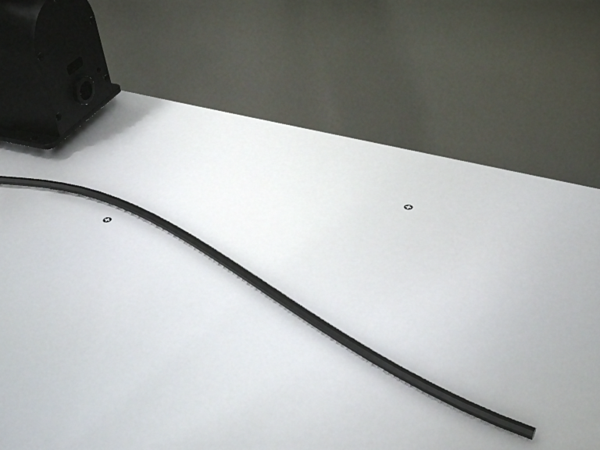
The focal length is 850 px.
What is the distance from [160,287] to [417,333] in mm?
130

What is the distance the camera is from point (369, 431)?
0.34m

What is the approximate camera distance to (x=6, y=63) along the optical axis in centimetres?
49.9

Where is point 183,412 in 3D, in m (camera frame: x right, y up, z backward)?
(-0.049, -0.079, -0.357)

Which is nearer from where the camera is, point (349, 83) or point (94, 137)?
point (94, 137)

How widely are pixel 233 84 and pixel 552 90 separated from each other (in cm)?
40.2

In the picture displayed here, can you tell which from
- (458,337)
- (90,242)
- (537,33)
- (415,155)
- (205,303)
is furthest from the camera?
(537,33)

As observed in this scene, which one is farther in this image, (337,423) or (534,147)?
(534,147)

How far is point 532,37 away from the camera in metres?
0.90

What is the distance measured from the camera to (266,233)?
0.45 m

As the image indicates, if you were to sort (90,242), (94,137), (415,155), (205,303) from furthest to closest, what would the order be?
(94,137)
(415,155)
(90,242)
(205,303)

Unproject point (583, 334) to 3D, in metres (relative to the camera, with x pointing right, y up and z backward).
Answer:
(0.128, -0.050, -0.382)

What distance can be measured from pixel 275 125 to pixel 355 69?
0.48 meters

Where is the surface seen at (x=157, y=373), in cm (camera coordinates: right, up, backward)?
(-6.3, -6.6, -37.5)

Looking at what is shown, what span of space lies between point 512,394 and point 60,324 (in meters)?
0.21

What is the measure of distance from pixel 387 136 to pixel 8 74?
60.7 cm

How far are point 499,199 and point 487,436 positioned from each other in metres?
0.17

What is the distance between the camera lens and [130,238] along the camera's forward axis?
0.46 metres

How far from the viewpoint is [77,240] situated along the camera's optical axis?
0.46 m

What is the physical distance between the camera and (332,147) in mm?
520

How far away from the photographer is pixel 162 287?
1.383 ft

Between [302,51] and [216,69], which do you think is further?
[216,69]

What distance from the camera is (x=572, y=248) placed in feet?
1.42
